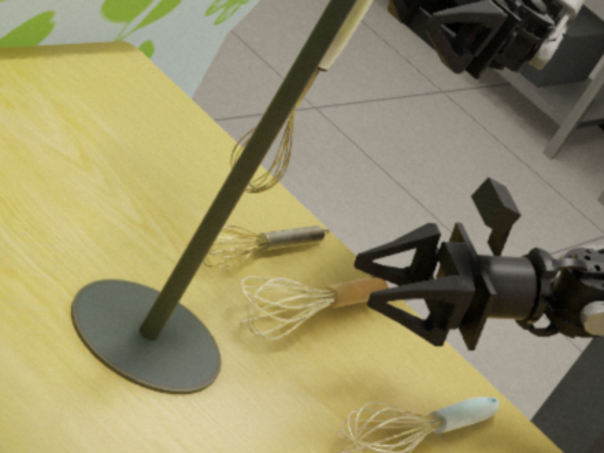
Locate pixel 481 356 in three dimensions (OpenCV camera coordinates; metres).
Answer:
(0.366, 0.265, 3.257)

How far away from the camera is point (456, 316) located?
4.555ft

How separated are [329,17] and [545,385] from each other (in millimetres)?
2166

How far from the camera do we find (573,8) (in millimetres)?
1551

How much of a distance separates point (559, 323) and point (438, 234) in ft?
0.475

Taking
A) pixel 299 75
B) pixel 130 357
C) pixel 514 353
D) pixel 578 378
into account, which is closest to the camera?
pixel 299 75

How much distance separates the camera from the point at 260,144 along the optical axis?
4.252 feet

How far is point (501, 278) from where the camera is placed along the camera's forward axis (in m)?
1.415

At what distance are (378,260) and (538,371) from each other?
0.407 m

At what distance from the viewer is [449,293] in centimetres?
137.3

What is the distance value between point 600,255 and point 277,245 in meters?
0.338

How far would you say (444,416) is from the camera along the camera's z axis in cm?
148.5

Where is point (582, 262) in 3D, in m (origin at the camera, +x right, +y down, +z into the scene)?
(0.252, 0.032, 1.434)

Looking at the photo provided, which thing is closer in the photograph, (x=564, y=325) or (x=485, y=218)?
(x=485, y=218)

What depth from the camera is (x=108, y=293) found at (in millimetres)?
1423

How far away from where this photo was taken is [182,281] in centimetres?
136.4

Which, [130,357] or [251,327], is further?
[251,327]

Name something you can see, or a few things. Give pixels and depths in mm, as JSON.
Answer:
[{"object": "small steel whisk", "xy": [285, 237], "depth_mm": 1626}, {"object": "dark grey utensil rack", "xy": [104, 320], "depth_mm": 1387}, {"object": "wooden handled whisk", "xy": [332, 296], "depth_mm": 1571}, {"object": "blue handled whisk", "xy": [464, 413], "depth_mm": 1514}]
